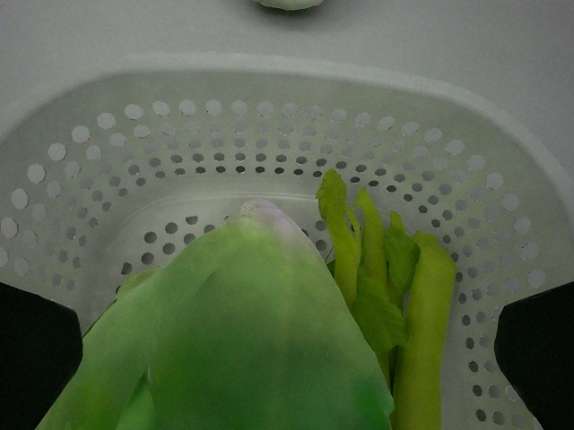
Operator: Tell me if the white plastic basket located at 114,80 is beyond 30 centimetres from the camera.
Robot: no
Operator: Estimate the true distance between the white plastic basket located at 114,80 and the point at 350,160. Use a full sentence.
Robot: The vector from the white plastic basket located at 114,80 to the point at 350,160 has a length of 12.1 centimetres.
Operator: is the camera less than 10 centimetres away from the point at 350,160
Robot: no
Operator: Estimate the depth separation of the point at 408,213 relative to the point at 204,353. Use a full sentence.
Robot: The extra depth of the point at 408,213 over the point at 204,353 is 12.0 centimetres.
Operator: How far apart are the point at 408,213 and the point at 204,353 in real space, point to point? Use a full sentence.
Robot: Measured point to point, the point at 408,213 and the point at 204,353 are 16.0 centimetres apart.
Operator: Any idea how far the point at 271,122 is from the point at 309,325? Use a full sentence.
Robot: The point at 271,122 and the point at 309,325 sit about 10.0 centimetres from each other.
